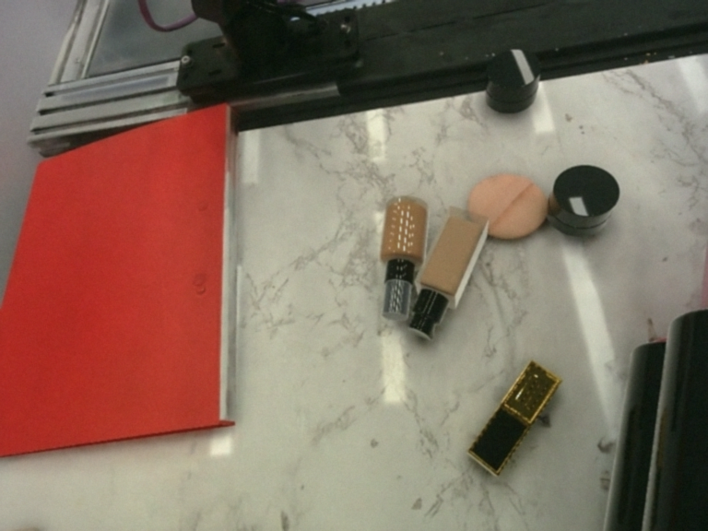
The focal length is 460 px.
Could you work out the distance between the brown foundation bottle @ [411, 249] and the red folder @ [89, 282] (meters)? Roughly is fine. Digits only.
0.30

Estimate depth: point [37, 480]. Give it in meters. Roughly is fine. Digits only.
0.37

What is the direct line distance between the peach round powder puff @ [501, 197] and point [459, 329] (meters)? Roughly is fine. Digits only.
0.11

